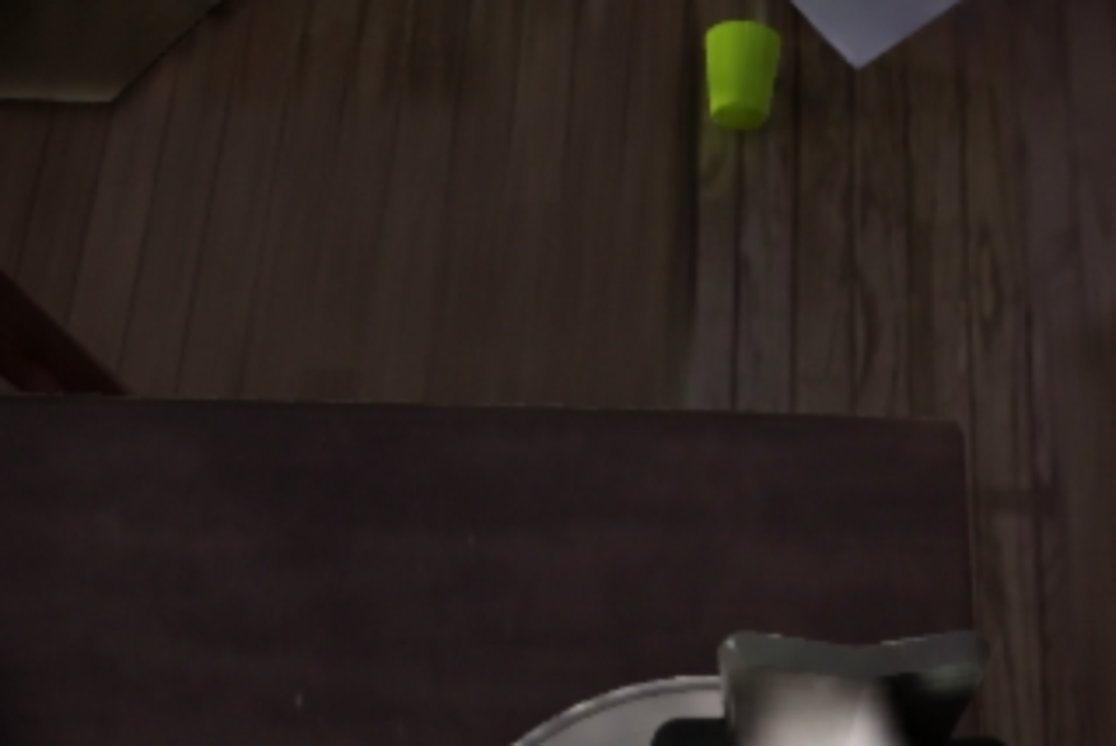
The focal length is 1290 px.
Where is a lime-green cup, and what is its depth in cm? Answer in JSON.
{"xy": [736, 64], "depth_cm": 126.7}
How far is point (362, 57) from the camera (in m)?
1.33
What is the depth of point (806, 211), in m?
1.29
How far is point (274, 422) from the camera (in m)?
0.41
